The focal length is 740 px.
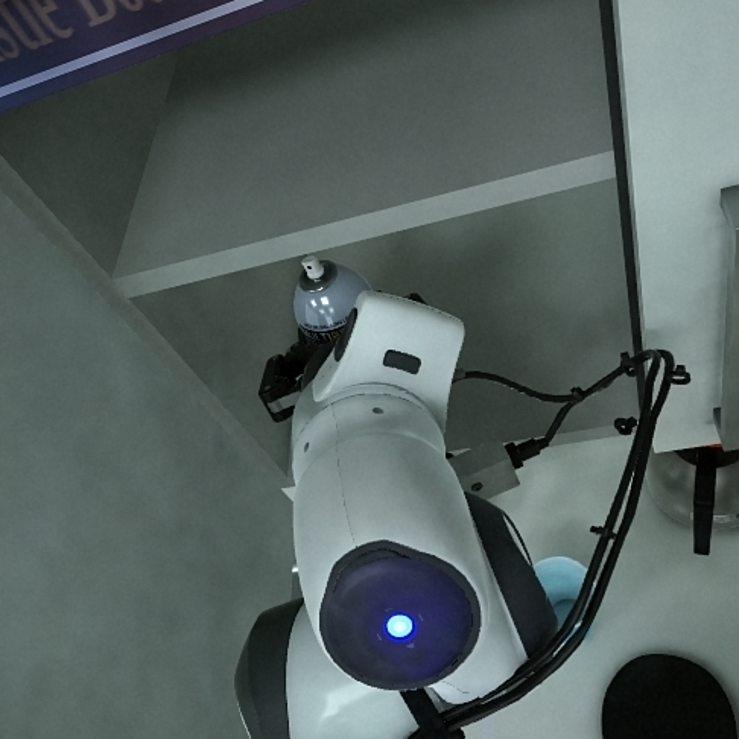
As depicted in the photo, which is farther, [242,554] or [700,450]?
[700,450]

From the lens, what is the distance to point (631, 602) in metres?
1.013

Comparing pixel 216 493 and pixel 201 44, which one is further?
pixel 201 44

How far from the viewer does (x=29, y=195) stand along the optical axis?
435mm

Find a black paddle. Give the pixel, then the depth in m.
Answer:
(643, 732), 0.908 m

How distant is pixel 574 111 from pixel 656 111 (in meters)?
0.078

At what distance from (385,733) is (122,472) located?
0.711 ft

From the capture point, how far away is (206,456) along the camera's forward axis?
56.2 centimetres

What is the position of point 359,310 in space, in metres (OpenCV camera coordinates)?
(-0.006, -0.032, 0.413)

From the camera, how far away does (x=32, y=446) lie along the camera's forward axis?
38.8 cm

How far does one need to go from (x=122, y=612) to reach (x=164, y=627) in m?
0.045

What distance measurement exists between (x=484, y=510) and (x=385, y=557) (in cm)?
10.2

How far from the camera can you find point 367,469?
34.4 centimetres

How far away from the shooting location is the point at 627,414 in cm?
62.8

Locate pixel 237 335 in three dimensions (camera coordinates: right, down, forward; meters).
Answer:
(-0.117, -0.030, 0.661)

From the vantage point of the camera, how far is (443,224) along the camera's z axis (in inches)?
32.96

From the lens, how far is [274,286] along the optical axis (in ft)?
2.515

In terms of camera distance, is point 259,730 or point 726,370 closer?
point 259,730
